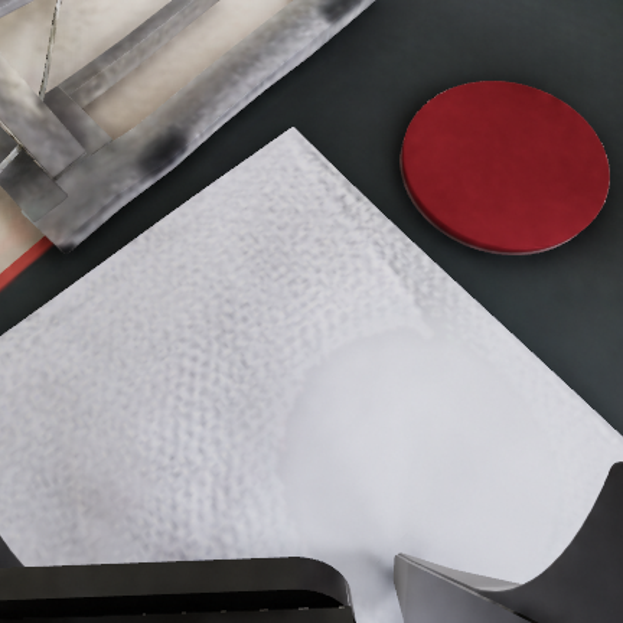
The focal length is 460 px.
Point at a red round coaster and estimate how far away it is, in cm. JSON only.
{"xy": [542, 178], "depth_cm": 19.1}
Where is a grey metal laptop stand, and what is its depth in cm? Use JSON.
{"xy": [98, 182], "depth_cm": 19.2}
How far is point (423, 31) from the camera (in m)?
0.230
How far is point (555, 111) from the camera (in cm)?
20.2
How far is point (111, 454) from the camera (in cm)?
16.2
